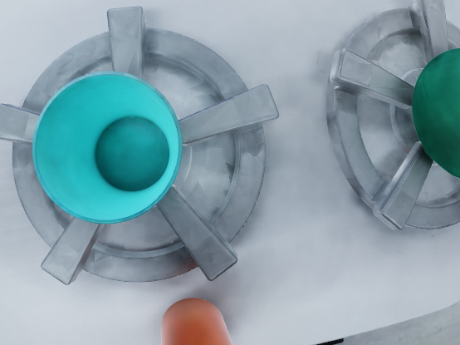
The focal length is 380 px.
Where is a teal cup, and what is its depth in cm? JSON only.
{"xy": [93, 125], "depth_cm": 16.4}
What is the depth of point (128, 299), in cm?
20.8
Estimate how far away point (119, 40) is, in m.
0.16
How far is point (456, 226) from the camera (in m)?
0.20
